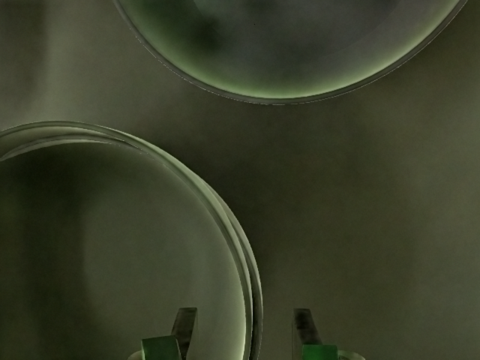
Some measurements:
Q: fingertips to point column 291, row 87, forward component along the approach axis only (m)? Return JSON.
A: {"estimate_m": 0.056}
Q: Project the fingertip-to-point column 47, row 114 vector onto the approach axis: how long is it (m)? Return JSON.
A: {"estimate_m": 0.125}
Q: how far is the hand from point column 331, row 6 at the finger tips
Answer in m. Return JSON.
A: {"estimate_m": 0.168}
Q: To aim at point column 47, row 114, where should the TCP go, across and up or down (m)? Return JSON. Positive means left and down.
A: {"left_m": 0.121, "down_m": -0.079}
